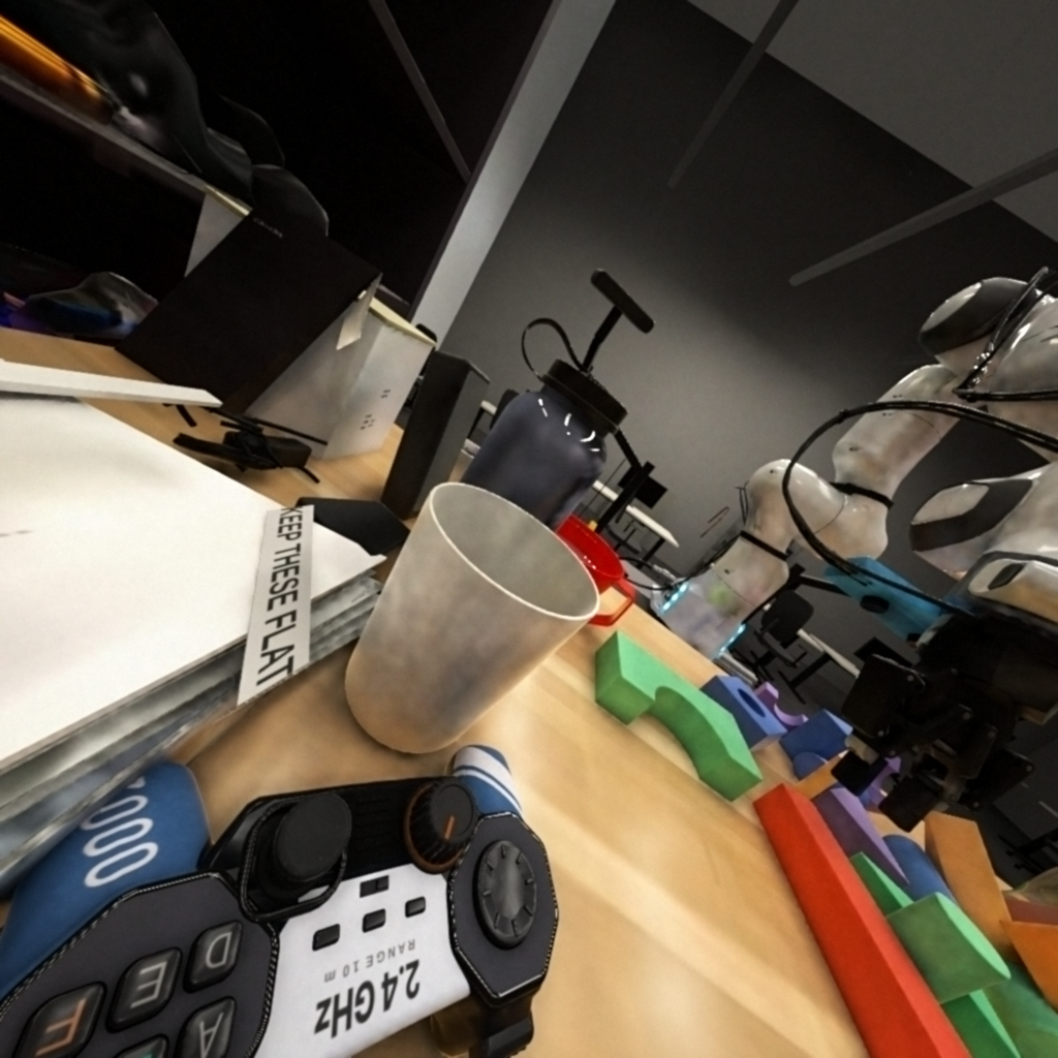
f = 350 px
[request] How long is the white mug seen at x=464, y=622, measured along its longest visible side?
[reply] 14.0 cm
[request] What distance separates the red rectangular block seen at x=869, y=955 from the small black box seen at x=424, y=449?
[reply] 46.8 cm
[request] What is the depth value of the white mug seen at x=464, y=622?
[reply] 13.5 cm
